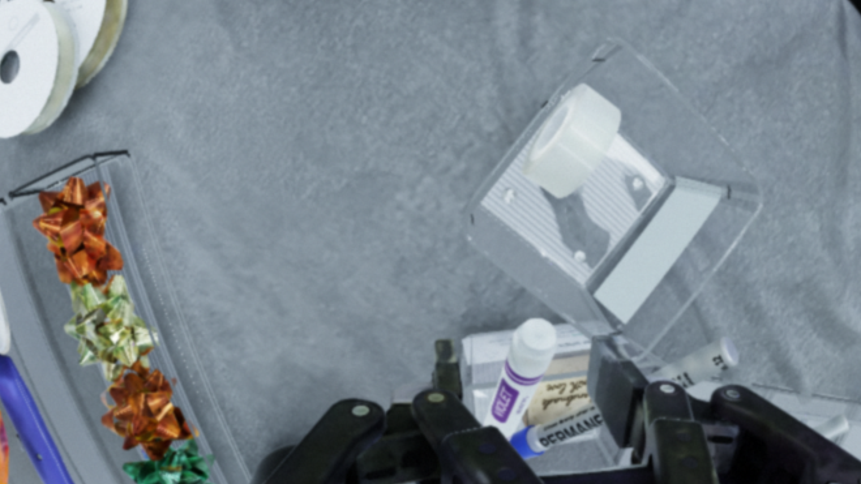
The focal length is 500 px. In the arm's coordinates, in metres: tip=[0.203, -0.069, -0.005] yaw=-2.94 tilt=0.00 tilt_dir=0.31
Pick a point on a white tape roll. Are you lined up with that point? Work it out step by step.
White tape roll: at (579, 137)
Going straight down, the gripper lands at: (519, 350)
Offset right in the picture ≈ 0.030 m
Offset up in the picture ≈ 0.077 m
Picture right, in the arm's axes = (cos(yaw), sin(yaw)) = (cos(-2.94), sin(-2.94)) = (-0.980, -0.200)
Picture up, in the arm's axes = (-sin(yaw), cos(yaw)) = (0.200, -0.980)
Move = offset right × picture right + offset up × picture up = 0.030 × (-0.980, -0.200) + 0.077 × (0.200, -0.980) = (-0.014, -0.081) m
Target = tip + move = (0.203, -0.069) + (-0.014, -0.081) = (0.189, -0.150) m
Length of the move = √((-0.014)² + (-0.081)²) = 0.082 m
Lined up (within 0.02 m)? 0.082 ≥ 0.02, so no
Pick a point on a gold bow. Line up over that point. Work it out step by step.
Gold bow: at (124, 335)
Going straight down, the gripper lands at: (519, 350)
Offset right in the picture ≈ -0.204 m
Offset up in the picture ≈ -0.023 m (measured in the arm's xy plane; from this camera angle, the point appears above the landing spot)
Picture right, in the arm's axes = (cos(yaw), sin(yaw)) = (cos(-2.94), sin(-2.94)) = (-0.980, -0.200)
Picture up, in the arm's axes = (-sin(yaw), cos(yaw)) = (0.200, -0.980)
Move = offset right × picture right + offset up × picture up = -0.204 × (-0.980, -0.200) + (-0.023) × (0.200, -0.980) = (0.195, 0.063) m
Target = tip + move = (0.203, -0.069) + (0.195, 0.063) = (0.398, -0.006) m
Length of the move = √(0.195² + 0.063²) = 0.205 m
Lined up before moving (within 0.02 m)? 0.205 ≥ 0.02, so no
